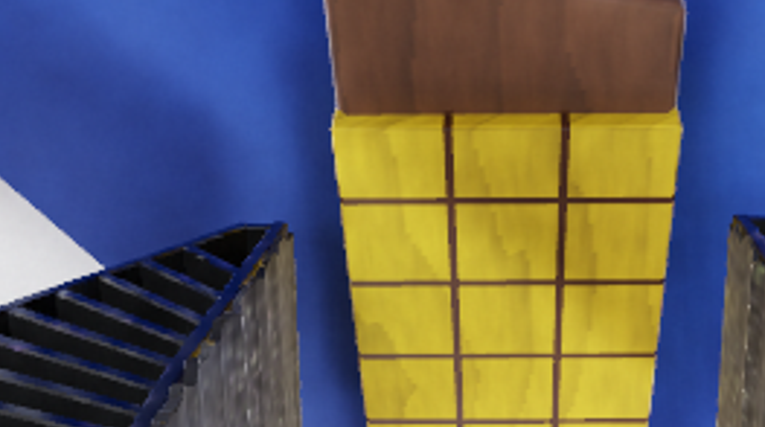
distance, fingertips to the spot at pixel (164, 228): 3.8cm
sideways move to the spot at pixel (10, 152): left: 4.9cm
the spot at pixel (10, 152) up/down offset (gripper frame): up: 1.6cm
forward fingertip travel left to the spot at pixel (10, 152): 0.8cm
